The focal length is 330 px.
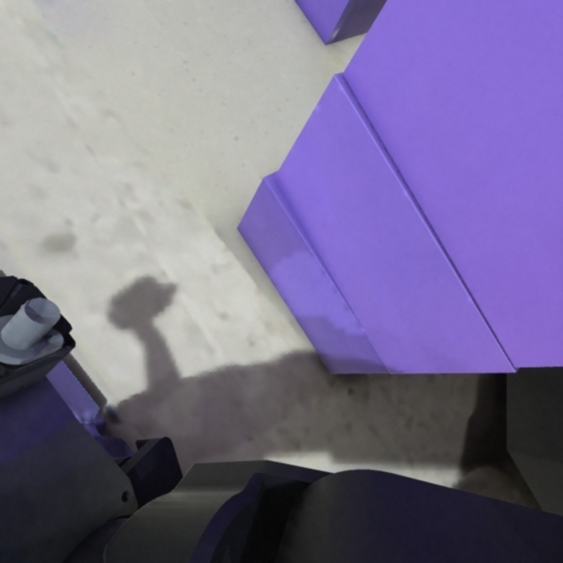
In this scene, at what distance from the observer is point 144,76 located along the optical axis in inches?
10.65

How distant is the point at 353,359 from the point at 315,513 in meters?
0.14

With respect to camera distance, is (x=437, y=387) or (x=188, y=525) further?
(x=437, y=387)

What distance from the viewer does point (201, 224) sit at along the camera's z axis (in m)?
0.26

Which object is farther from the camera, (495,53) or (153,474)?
(153,474)

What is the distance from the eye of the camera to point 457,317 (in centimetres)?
13.6

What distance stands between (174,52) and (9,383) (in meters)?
0.30

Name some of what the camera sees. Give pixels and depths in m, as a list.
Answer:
- purple box (350,355): 0.222 m
- purple carton (325,185): 0.164 m

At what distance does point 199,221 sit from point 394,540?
0.23 metres

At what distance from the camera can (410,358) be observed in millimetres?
172

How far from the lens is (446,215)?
0.12 meters

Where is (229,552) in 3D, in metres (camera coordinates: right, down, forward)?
(-0.013, 0.066, 0.081)

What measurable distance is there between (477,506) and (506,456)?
0.29 m

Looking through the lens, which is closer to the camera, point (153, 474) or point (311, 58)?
point (153, 474)

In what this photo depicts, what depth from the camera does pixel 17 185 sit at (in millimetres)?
220

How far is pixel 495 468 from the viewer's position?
0.976 feet

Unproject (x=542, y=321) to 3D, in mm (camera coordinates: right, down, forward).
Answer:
(85, 13, 109)

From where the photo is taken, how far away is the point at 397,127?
121 mm
